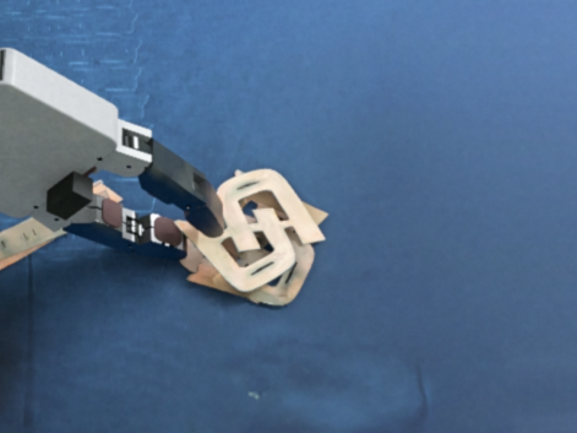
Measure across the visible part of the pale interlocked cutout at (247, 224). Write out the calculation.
Actual size ≈ 11.3 cm
Opposite edges: (219, 187), (284, 272)
Size in pixels = √((284 - 219)² + (272 - 187)²) = 107 px
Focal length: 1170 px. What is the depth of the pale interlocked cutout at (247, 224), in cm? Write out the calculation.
Depth = focal length × actual size / size in pixels = 1170 × 11.3 / 107 = 123.6 cm
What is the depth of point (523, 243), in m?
1.224
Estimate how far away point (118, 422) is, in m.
1.108
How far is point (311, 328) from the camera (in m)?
1.165
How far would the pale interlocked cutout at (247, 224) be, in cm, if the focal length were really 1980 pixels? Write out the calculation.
Depth = focal length × actual size / size in pixels = 1980 × 11.3 / 107 = 209.1 cm
